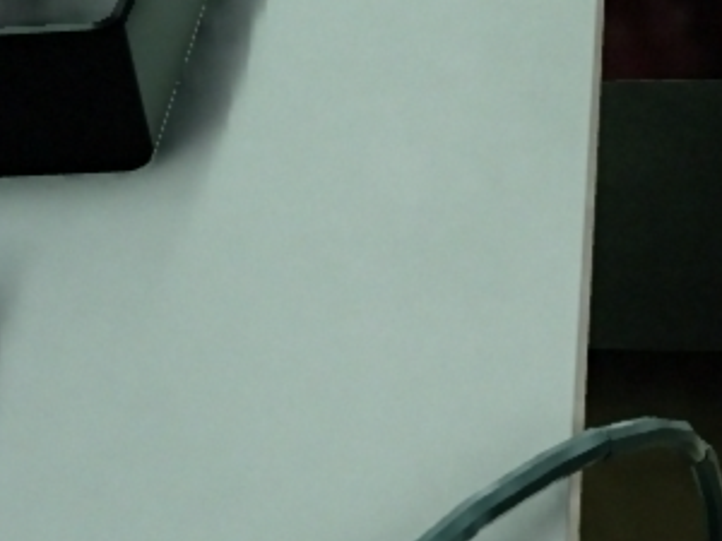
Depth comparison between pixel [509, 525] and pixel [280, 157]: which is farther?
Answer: pixel [280, 157]
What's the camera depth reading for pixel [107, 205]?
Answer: 259 mm
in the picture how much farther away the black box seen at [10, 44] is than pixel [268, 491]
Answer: 50 mm
